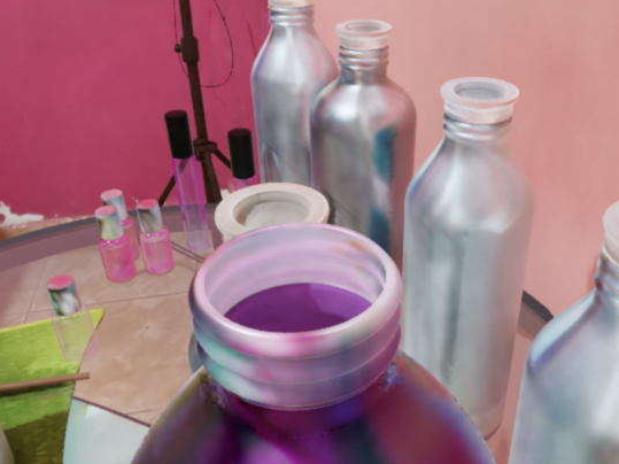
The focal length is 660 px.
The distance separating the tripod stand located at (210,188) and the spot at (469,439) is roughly 150 cm.
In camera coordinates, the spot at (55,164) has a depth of 185 cm.
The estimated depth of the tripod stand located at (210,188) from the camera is 160 cm.
